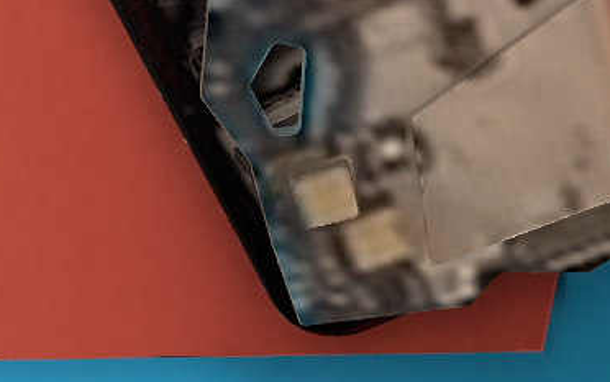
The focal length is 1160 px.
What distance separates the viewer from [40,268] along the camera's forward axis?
0.14 meters

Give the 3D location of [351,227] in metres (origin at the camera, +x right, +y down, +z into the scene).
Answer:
(0.005, 0.004, 0.131)

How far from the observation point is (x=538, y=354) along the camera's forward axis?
6.48 inches

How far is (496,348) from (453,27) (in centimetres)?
5.0

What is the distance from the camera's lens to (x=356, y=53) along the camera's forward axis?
0.12m

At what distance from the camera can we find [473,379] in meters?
0.17

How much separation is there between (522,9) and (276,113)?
0.091 ft

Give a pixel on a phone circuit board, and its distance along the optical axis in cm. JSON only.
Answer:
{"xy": [597, 86], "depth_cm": 12.4}

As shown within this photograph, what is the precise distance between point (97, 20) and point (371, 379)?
2.61 inches

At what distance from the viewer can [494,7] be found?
120 millimetres

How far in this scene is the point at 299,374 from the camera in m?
0.16

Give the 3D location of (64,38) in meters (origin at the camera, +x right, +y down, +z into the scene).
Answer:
(-0.027, -0.017, 0.127)

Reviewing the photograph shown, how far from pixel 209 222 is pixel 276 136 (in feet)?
0.06

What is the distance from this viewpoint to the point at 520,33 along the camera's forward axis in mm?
122

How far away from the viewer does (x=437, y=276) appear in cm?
13.5
